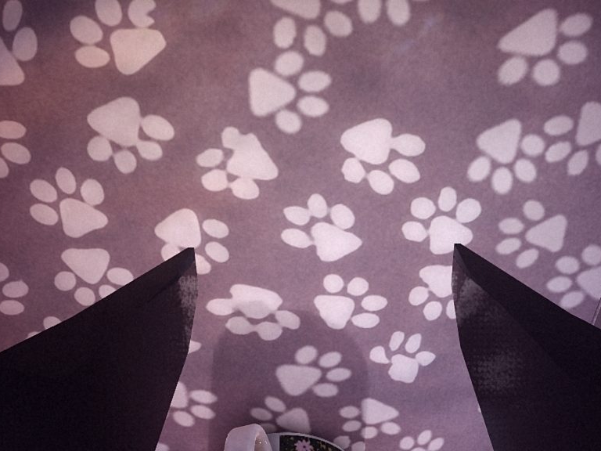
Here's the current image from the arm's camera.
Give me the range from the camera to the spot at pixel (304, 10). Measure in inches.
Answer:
~8.9 in
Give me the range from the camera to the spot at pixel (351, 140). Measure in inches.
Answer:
~9.8 in
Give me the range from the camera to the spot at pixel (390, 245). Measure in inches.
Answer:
~10.8 in
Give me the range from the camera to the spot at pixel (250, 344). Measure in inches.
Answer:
~11.9 in
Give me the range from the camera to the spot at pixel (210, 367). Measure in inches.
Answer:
~12.3 in
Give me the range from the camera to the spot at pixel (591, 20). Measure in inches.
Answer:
~8.7 in
